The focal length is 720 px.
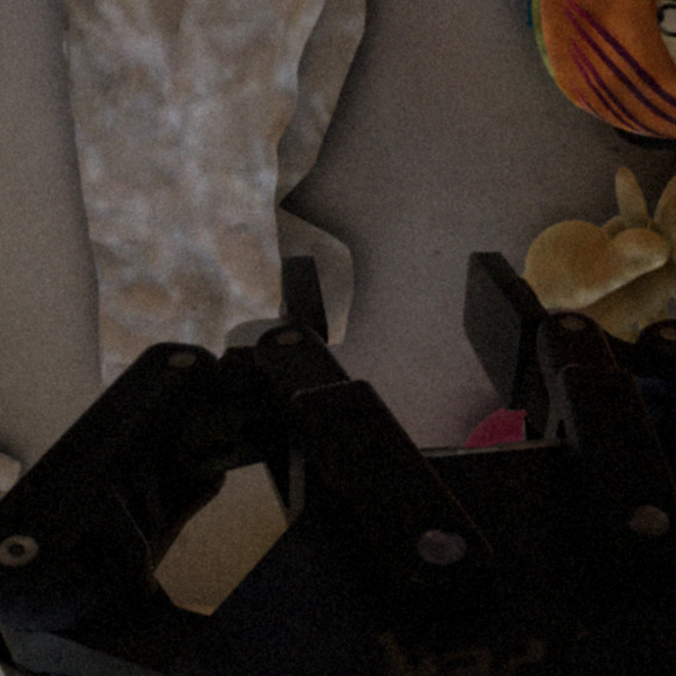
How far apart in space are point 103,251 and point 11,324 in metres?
0.072

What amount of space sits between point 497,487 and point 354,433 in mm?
21

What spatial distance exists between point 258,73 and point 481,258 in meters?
0.096

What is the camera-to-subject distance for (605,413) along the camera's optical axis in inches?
3.84

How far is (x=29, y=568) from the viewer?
7.5cm

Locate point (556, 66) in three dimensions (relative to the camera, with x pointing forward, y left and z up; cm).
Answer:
(18.6, -6.2, 7.4)

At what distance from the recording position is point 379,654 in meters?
0.071

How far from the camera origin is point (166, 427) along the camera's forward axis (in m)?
0.107

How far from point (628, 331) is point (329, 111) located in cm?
11.8

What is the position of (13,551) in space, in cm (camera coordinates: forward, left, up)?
(7.7, 3.7, -2.6)

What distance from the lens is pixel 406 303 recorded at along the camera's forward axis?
0.267m

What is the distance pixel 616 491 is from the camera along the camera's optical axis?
83 mm

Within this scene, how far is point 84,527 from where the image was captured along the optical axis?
0.269 ft

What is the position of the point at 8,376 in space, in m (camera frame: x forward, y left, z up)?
(0.314, 0.153, -0.021)

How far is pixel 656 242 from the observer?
194mm

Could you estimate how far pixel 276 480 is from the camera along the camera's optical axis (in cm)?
12.6
